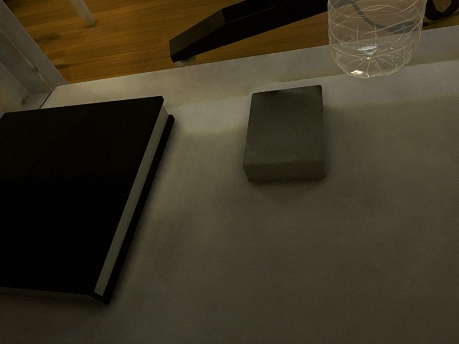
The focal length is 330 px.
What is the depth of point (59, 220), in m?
0.209
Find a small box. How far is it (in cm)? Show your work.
Position in the image: (296, 135)
Edge pixels: (246, 135), (324, 131)
Apparent size = sqrt((324 - 246)^2 + (135 - 131)^2) = 78 px
Physical size: about 4.9 cm
Distance from the camera = focal length * physical size / apparent size = 330 * 4.9 / 78 = 20.7 cm
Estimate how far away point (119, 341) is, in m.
0.178
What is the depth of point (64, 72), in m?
1.166
